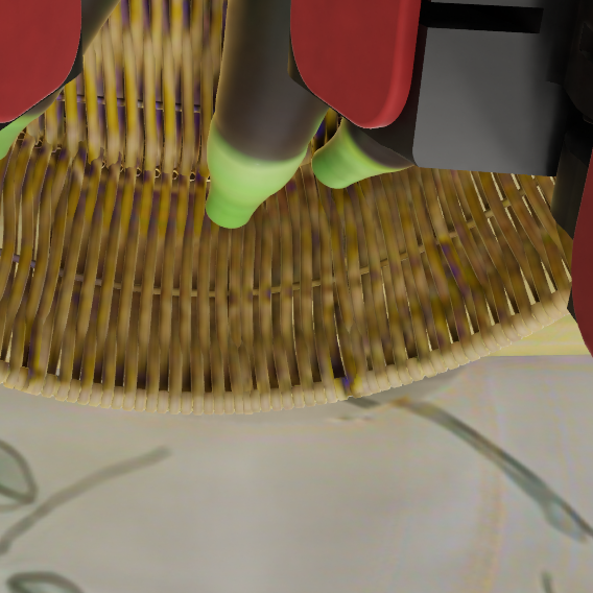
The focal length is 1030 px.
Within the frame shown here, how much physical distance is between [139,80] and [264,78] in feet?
0.192

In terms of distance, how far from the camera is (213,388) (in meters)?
0.297

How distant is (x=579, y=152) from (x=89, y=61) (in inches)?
8.02

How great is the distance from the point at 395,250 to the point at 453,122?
0.181m

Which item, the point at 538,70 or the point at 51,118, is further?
the point at 51,118

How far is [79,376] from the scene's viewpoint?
29.3cm

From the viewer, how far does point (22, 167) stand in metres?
0.304

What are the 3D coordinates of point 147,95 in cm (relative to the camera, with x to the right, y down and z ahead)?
(-4.4, -5.9, 30.0)

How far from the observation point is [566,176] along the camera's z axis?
0.387ft

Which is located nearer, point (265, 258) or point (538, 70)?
point (538, 70)

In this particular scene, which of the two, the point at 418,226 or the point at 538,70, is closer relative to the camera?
the point at 538,70

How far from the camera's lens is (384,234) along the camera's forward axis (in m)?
0.309

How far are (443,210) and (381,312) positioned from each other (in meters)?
0.035

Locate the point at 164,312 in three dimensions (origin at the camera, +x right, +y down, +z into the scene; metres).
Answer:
(-0.039, 0.005, 0.305)

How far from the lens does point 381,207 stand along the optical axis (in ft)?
1.025

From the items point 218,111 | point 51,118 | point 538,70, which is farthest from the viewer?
point 51,118

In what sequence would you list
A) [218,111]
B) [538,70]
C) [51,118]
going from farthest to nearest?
[51,118], [218,111], [538,70]

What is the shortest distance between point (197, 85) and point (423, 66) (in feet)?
0.623

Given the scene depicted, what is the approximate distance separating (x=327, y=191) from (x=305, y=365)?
57 millimetres

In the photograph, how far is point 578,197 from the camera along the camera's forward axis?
0.116m

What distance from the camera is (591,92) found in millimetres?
111

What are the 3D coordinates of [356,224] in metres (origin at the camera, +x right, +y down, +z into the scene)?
(0.018, -0.022, 0.316)

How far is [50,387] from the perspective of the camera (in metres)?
0.283
